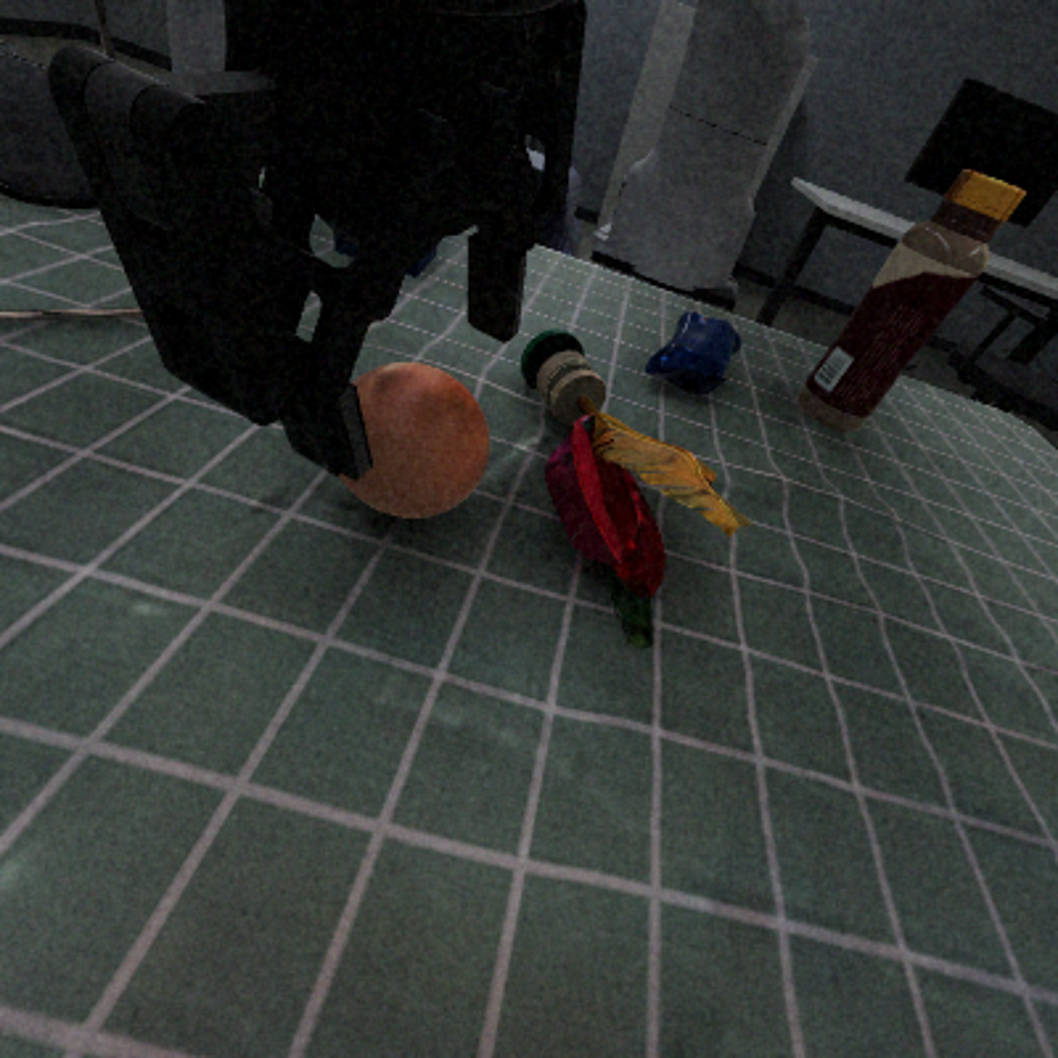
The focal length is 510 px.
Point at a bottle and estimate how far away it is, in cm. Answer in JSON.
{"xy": [945, 239], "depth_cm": 32.3}
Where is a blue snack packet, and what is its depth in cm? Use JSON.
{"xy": [699, 355], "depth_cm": 36.4}
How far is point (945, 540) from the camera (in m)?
0.328
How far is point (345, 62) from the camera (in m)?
0.092
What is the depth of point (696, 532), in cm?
26.5
